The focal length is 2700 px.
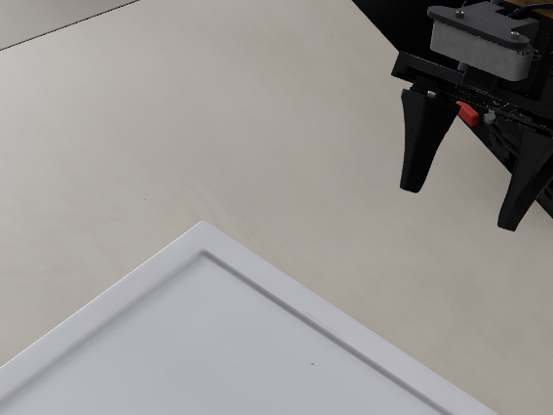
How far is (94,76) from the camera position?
228.2cm

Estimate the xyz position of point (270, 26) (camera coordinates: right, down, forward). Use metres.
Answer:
(-0.005, -0.156, 2.331)

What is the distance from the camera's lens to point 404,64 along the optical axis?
6.347ft

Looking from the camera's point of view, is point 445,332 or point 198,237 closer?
point 198,237

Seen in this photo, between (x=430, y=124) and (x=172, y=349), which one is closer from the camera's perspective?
(x=172, y=349)

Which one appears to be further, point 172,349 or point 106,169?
point 106,169

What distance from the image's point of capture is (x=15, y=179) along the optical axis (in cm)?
219.1

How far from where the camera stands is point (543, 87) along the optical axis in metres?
1.897

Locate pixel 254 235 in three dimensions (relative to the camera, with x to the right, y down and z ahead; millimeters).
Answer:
(-18, 22, 2144)

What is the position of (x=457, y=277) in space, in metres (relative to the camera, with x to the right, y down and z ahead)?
(0.142, 0.055, 2.110)

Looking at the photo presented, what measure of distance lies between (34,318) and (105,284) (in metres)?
0.065

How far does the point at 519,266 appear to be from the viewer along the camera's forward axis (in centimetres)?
212.0

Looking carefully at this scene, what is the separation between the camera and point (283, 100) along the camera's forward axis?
226.1cm

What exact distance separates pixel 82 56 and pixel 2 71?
0.070 meters

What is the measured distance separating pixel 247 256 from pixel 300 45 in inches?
21.64

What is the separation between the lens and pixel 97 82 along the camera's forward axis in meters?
2.277

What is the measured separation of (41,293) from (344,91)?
0.338 m

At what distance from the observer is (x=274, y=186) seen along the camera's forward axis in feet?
7.167

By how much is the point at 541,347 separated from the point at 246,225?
262 millimetres

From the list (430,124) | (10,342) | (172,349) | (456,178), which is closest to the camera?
(172,349)

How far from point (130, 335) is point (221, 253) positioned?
0.304 feet

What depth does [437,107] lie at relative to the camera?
1.921 m

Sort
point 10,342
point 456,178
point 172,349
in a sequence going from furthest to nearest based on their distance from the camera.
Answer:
point 456,178, point 10,342, point 172,349
